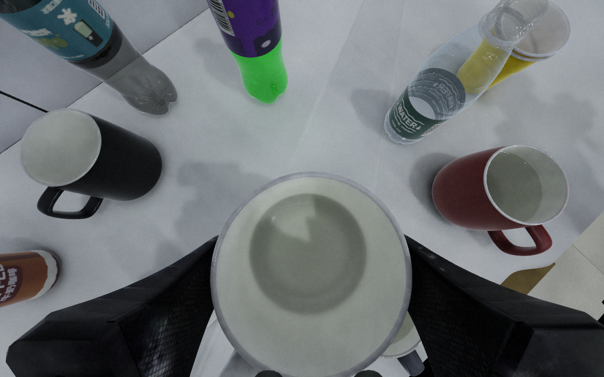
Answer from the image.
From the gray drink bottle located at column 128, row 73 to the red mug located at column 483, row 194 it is 38.8 centimetres.
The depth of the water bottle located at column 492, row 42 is 15.0 centimetres.
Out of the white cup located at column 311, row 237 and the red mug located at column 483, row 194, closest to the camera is the white cup.
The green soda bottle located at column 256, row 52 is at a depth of 21.2 centimetres.
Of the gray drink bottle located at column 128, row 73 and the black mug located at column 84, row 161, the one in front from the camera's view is the gray drink bottle.
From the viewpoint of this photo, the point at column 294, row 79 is 32.2 centimetres away.
